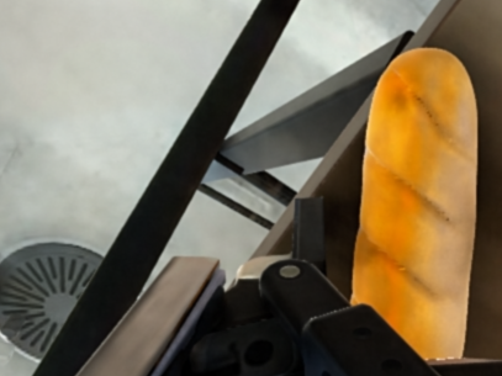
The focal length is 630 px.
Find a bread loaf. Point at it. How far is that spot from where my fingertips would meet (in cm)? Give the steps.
Where the fingertips would meet: at (425, 217), depth ≈ 17.5 cm
Bread loaf: at (419, 95), depth ≈ 13.7 cm
Forward = object depth - fingertip depth = 13.7 - 17.5 = -3.8 cm
Right of the fingertips ≈ -0.7 cm
Down from the fingertips ≈ -2.7 cm
Total distance = √(forward² + right² + down²) = √((-3.8)² + (-0.7)² + (-2.7)²) = 4.7 cm
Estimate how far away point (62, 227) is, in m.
0.932
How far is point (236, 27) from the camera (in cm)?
83.4
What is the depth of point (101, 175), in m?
0.904
